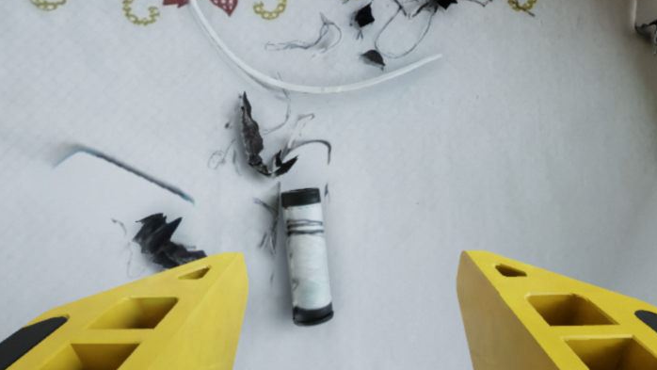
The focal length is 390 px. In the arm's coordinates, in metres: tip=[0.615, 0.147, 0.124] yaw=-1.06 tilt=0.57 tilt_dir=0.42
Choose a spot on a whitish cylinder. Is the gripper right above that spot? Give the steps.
Whitish cylinder: at (300, 253)
Where the gripper would land: (339, 213)
Offset right in the image ≈ -0.018 m
Offset up in the image ≈ -0.015 m
Image right, in the arm's axes = (cos(yaw), sin(yaw)) = (cos(-1.06), sin(-1.06)) = (0.489, -0.872)
Image up, in the arm's axes = (-sin(yaw), cos(yaw)) = (0.872, 0.489)
Move = offset right × image right + offset up × image up = -0.018 × (0.489, -0.872) + (-0.015) × (0.872, 0.489) = (-0.022, 0.008) m
New position = tip + move = (0.615, 0.147) + (-0.022, 0.008) = (0.593, 0.155) m
Distance to move = √((-0.022)² + 0.008²) = 0.023 m
Lined up (within 0.02 m)? 0.023 ≥ 0.02, so no
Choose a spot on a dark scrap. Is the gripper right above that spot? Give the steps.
Dark scrap: at (250, 139)
Where the gripper would land: (339, 213)
Offset right in the image ≈ -0.042 m
Offset up in the image ≈ 0.037 m
Image right, in the arm's axes = (cos(yaw), sin(yaw)) = (cos(-1.06), sin(-1.06)) = (0.489, -0.872)
Image up, in the arm's axes = (-sin(yaw), cos(yaw)) = (0.872, 0.489)
Move = offset right × image right + offset up × image up = -0.042 × (0.489, -0.872) + 0.037 × (0.872, 0.489) = (0.012, 0.055) m
New position = tip + move = (0.615, 0.147) + (0.012, 0.055) = (0.627, 0.202) m
Distance to move = √(0.012² + 0.055²) = 0.056 m
Lined up (within 0.02 m)? 0.056 ≥ 0.02, so no
